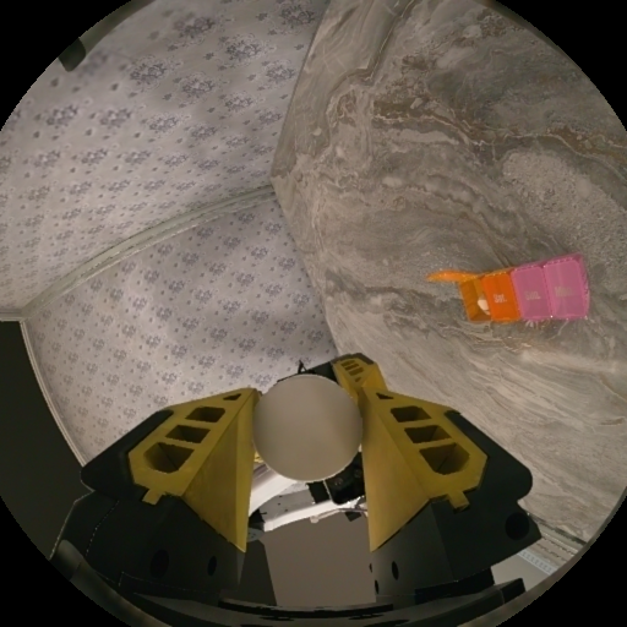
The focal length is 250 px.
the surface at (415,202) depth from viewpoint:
23 cm.
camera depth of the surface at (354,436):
8 cm.
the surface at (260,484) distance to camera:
29 cm.
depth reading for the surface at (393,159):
22 cm.
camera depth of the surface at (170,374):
63 cm.
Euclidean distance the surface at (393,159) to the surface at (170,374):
72 cm.
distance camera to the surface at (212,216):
63 cm.
